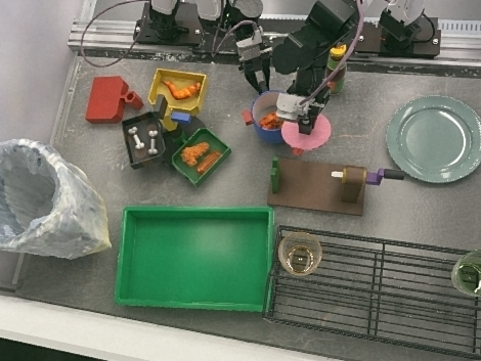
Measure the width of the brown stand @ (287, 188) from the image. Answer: 0.12 m
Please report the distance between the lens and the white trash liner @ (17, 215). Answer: 1.29 m
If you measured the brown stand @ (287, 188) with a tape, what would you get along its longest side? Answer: 0.23 m
